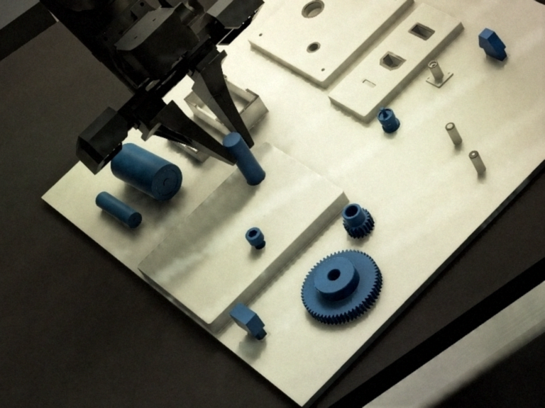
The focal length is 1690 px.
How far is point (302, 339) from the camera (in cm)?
126.1
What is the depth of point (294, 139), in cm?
140.0
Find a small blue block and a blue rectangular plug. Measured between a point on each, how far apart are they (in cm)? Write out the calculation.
Small blue block: pixel (488, 45), depth ~ 134.8 cm
Blue rectangular plug: pixel (248, 324), depth ~ 125.8 cm
Gap in the image plane ~ 28.8 cm
Depth gap = 134.8 - 125.8 = 9.0 cm
Straight-line distance = sqrt(gap in the image plane**2 + depth gap**2) = sqrt(28.8**2 + 9.0**2) = 30.2 cm
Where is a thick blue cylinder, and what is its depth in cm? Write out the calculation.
Pixel: (154, 168)
Edge pixels: (137, 189), (156, 154)
Size in pixels = sqrt((156 - 137)**2 + (189 - 154)**2) = 40 px
True size ~ 3.3 cm
Distance from the camera = focal length * true size / size in pixels = 1690 * 3.3 / 40 = 139.4 cm
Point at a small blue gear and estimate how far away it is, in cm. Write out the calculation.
Pixel: (353, 213)
Edge pixels: (347, 205), (366, 236)
Size in pixels = sqrt((366 - 347)**2 + (236 - 205)**2) = 36 px
True size ~ 2.8 cm
Distance from the camera = focal length * true size / size in pixels = 1690 * 2.8 / 36 = 131.4 cm
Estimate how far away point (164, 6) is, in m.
1.293
